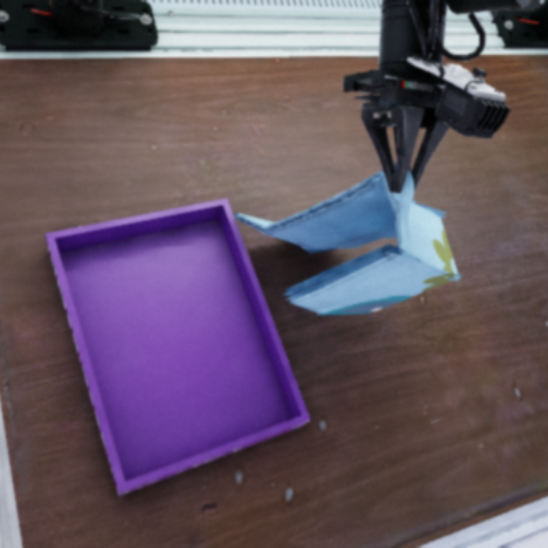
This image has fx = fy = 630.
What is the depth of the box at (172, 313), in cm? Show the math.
Actual size ≈ 29.3 cm
Edge pixels: (144, 213), (215, 460)
Size in pixels = √((215 - 144)² + (460 - 213)²) = 257 px
Depth = focal length × actual size / size in pixels = 630 × 29.3 / 257 = 71.8 cm
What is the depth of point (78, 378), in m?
0.677
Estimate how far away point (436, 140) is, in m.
0.553
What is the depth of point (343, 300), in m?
0.666
